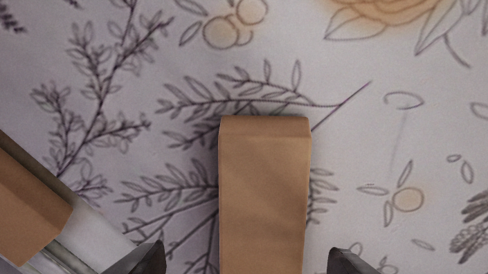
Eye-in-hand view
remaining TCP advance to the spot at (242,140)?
1.9 cm
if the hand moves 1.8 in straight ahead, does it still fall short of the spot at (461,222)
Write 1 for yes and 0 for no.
0
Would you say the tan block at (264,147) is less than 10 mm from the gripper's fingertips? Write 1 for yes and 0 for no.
0
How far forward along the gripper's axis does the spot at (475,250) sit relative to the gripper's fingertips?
1.8 cm
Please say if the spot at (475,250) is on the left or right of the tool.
Right
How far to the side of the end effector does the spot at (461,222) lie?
Right 6.8 cm
